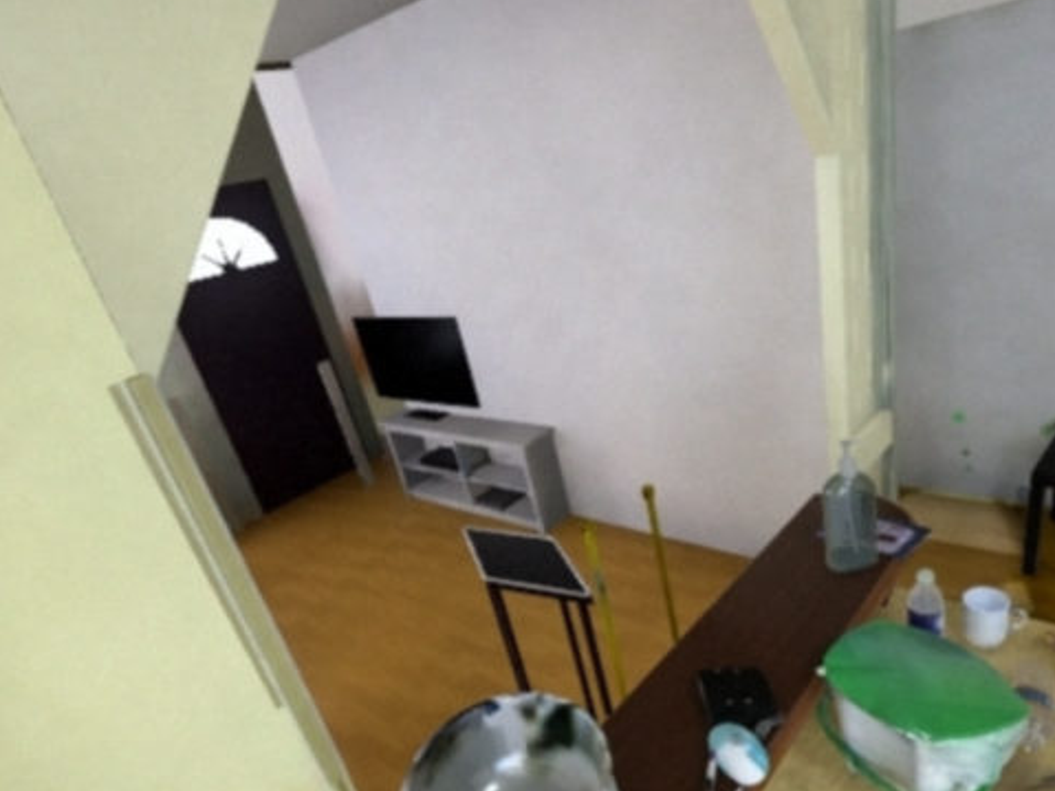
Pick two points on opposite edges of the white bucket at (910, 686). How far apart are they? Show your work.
Real span ≈ 24.9 cm
Opposite edges: (865, 777), (970, 652)
Span in the image = sqrt((970 - 865)^2 + (777 - 652)^2) = 163 px
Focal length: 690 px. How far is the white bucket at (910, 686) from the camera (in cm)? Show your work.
Distance from the camera = focal length * real span / span in the image = 690 * 24.9 / 163 = 105.4 cm
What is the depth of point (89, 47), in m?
0.45
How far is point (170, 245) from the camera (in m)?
0.50
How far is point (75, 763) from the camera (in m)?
0.51
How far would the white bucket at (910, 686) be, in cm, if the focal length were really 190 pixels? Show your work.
Distance from the camera = focal length * real span / span in the image = 190 * 24.9 / 163 = 29.0 cm
